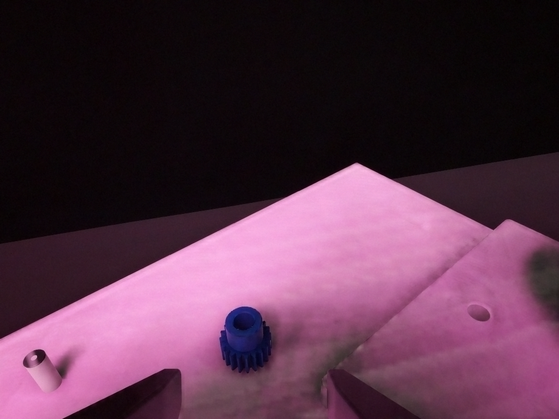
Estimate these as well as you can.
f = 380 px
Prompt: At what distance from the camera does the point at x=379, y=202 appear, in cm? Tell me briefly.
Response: From the lens, the point at x=379, y=202 is about 25.5 cm away.

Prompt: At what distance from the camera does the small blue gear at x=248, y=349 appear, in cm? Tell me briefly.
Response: From the lens, the small blue gear at x=248, y=349 is about 15.6 cm away.

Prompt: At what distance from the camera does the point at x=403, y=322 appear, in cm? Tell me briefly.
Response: From the lens, the point at x=403, y=322 is about 16.3 cm away.

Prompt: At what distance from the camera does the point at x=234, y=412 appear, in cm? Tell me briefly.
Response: From the lens, the point at x=234, y=412 is about 14.7 cm away.

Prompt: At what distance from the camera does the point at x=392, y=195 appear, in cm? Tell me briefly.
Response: From the lens, the point at x=392, y=195 is about 26.1 cm away.

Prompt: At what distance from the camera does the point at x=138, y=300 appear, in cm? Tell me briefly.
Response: From the lens, the point at x=138, y=300 is about 19.1 cm away.

